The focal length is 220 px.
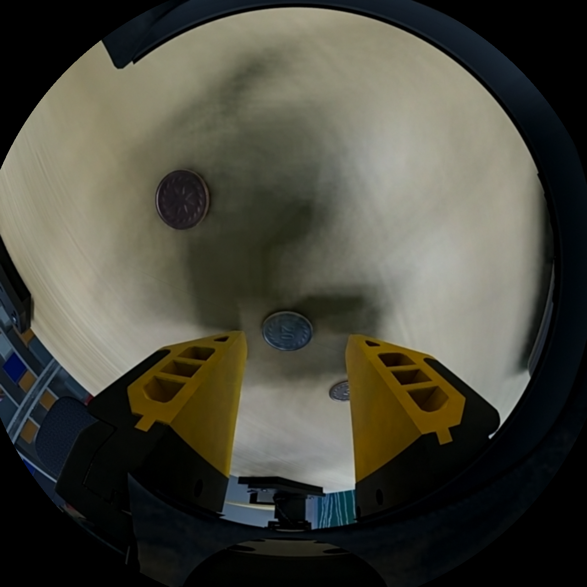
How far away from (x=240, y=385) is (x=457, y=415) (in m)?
0.083

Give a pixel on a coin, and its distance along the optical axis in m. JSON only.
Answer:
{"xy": [289, 327], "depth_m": 0.101}

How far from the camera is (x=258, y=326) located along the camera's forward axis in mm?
105

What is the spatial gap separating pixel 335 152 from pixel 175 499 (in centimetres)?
8.7

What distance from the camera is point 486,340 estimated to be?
0.110m

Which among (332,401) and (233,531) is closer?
(233,531)

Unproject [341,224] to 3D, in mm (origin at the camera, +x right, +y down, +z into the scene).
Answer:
(18, -26, 78)

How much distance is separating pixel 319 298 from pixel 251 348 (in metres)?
0.047

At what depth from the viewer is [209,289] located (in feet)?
0.310

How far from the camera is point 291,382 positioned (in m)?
0.128

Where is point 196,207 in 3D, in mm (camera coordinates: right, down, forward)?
(-36, -32, 73)

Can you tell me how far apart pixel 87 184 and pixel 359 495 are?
0.603 ft

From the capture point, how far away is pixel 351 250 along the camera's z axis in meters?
0.083

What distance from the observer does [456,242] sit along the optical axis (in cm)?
7.8

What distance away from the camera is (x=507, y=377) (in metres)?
0.141

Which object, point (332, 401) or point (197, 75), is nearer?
point (197, 75)

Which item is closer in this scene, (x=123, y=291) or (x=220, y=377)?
(x=220, y=377)

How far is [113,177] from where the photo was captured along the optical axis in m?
0.065
